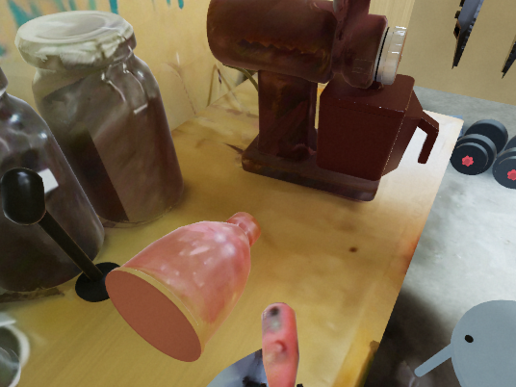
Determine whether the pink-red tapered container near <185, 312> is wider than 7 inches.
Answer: no
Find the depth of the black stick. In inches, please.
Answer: 10.3
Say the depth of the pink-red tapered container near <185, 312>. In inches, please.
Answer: 9.9
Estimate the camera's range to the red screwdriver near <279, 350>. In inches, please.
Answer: 7.3
